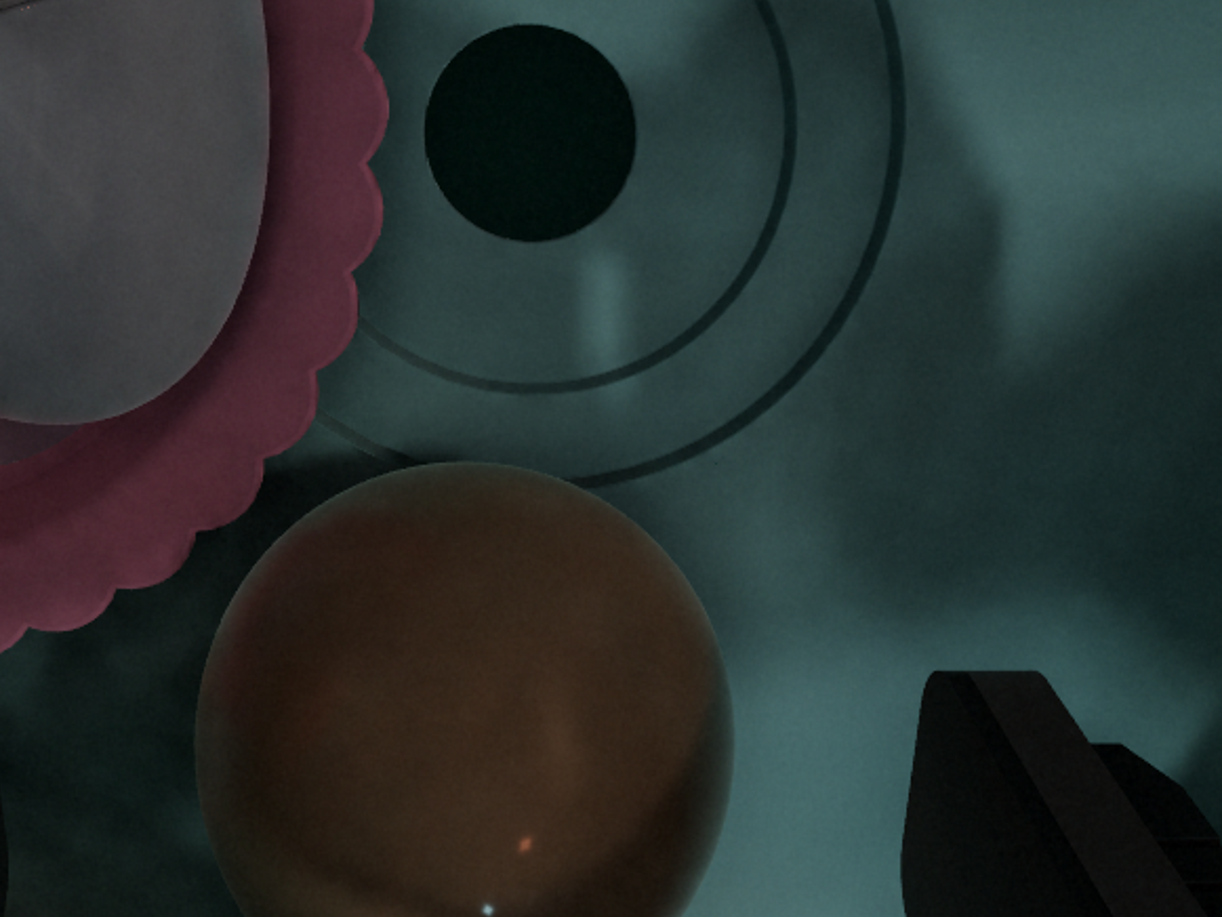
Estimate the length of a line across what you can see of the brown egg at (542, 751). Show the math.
Actual span ≈ 4.0 cm
Edge pixels: (195, 751), (736, 751)
Span in pixels = 736 − 195 = 541 px
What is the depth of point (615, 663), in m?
0.107
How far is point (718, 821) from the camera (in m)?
0.114
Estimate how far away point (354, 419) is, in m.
0.136
